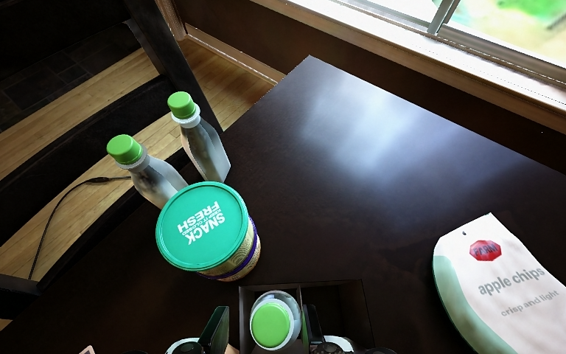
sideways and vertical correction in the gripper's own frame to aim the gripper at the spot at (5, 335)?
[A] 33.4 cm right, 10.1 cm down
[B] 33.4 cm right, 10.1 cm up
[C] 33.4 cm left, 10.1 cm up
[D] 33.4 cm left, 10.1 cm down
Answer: D
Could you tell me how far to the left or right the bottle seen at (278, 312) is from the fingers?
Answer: 0.7 cm right
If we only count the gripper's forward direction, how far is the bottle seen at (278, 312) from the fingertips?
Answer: 1.7 cm
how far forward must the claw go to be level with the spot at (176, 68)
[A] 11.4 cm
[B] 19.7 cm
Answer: B
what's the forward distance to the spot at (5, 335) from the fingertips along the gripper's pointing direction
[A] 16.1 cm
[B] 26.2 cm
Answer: A
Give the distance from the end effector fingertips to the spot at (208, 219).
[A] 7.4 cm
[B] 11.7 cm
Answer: B
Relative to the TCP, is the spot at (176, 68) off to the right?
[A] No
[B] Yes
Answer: A
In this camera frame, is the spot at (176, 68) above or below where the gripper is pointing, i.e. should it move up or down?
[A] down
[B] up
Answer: B
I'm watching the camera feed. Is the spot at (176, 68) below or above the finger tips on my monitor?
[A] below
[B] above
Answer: B
